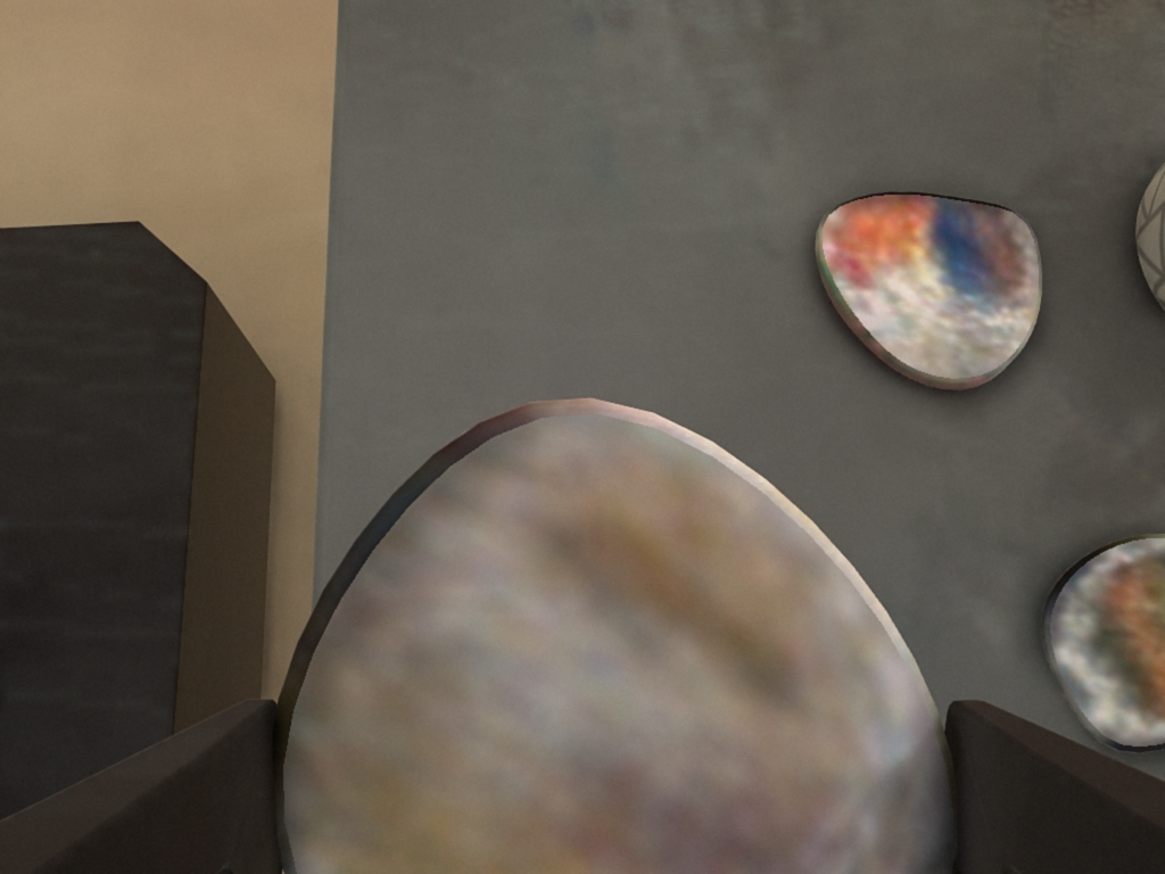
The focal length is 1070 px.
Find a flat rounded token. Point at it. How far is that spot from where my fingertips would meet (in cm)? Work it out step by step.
Where the fingertips would meet: at (612, 761), depth ≈ 9.6 cm
Flat rounded token: at (959, 307), depth ≈ 28.5 cm
Ahead = object depth − fingertip depth = 28.5 − 9.6 = 18.9 cm
Right of the fingertips ≈ 9.8 cm
Down from the fingertips ≈ -6.4 cm
Total distance = √(ahead² + right² + down²) = √(18.9² + 9.8² + (-6.4)²) = 22.2 cm
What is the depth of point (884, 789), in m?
0.090
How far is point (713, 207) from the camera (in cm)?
30.9
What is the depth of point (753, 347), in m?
0.293
